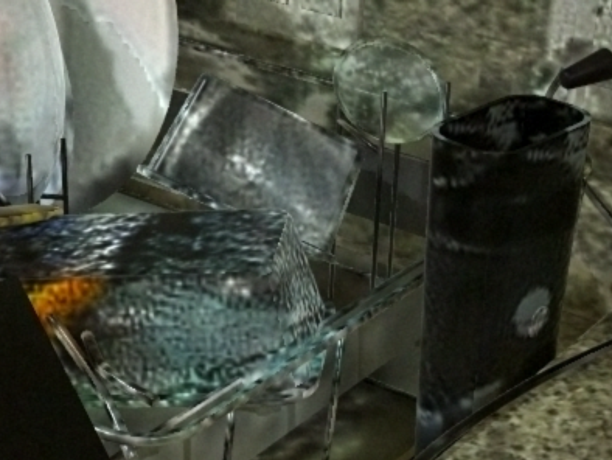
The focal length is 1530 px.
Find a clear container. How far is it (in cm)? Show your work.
Position in the image: (204, 157)
Endpoints: (173, 122), (347, 204)
Size in pixels = √((347 − 173)² + (204 − 122)²) = 192 px
Actual size ≈ 11.6 cm
Depth = focal length × actual size / size in pixels = 1530 × 11.6 / 192 = 92.4 cm
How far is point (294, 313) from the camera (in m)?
0.776
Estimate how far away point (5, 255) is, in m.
0.792
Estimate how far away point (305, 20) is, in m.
1.083
